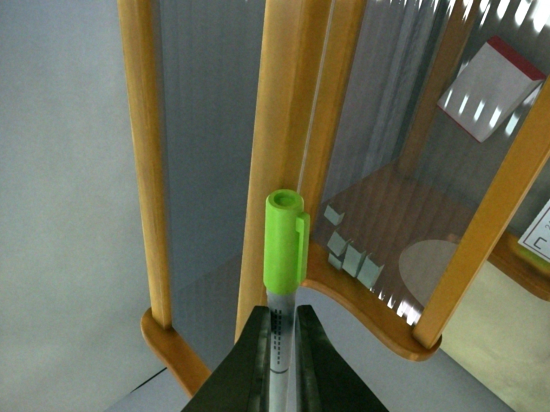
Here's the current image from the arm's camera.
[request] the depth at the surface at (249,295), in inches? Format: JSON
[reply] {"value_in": 9.4}
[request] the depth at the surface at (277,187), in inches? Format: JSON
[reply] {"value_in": 7.3}
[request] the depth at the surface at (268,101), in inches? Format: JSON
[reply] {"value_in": 6.6}
